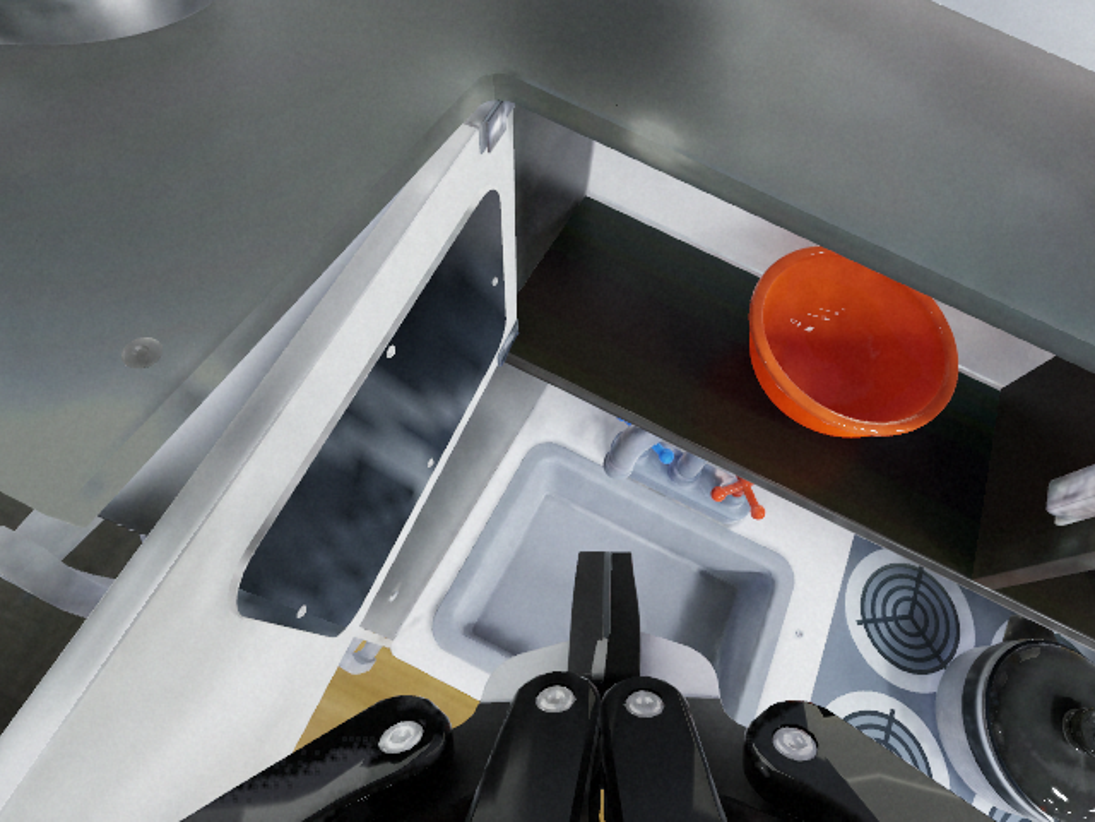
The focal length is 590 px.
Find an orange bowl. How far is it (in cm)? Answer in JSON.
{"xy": [875, 372], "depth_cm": 33.4}
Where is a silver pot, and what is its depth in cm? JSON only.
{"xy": [953, 685], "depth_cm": 46.0}
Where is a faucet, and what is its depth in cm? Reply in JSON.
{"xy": [632, 444], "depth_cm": 36.9}
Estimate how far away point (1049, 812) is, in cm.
39.5
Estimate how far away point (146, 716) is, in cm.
12.9
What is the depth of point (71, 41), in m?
0.15
